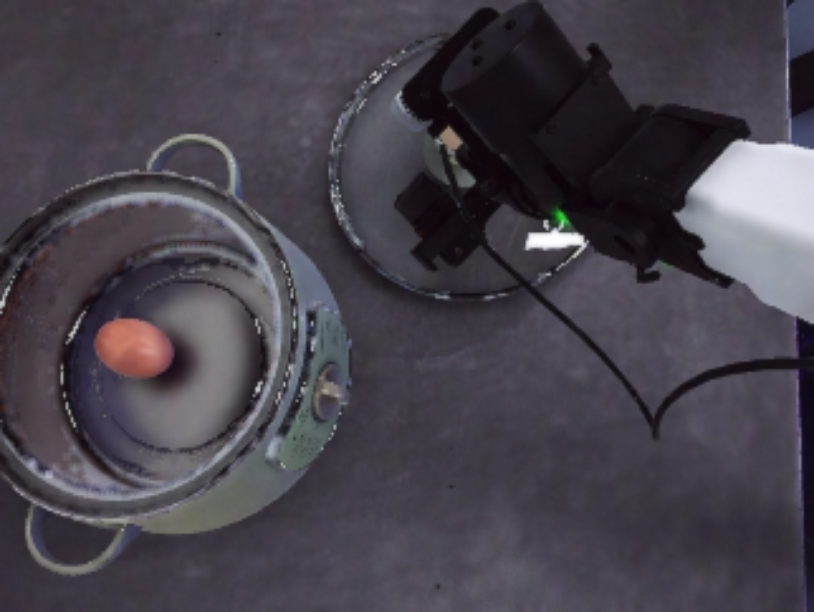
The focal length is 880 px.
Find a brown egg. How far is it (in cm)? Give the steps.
Location: (150, 345)
Endpoints: (96, 347), (171, 347)
Size in the image = 171 - 96 = 75 px
True size ≈ 5.3 cm
Distance = focal length × true size / size in the image = 880 × 5.3 / 75 = 62.2 cm
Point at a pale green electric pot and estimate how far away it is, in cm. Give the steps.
Location: (238, 317)
Endpoints: (66, 192), (231, 523)
Size in the image = √((231 - 66)² + (523 - 192)²) = 370 px
True size ≈ 26.0 cm
Distance = focal length × true size / size in the image = 880 × 26.0 / 370 = 61.8 cm
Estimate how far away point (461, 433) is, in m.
0.668
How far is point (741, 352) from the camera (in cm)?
65.1
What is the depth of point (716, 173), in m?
0.343
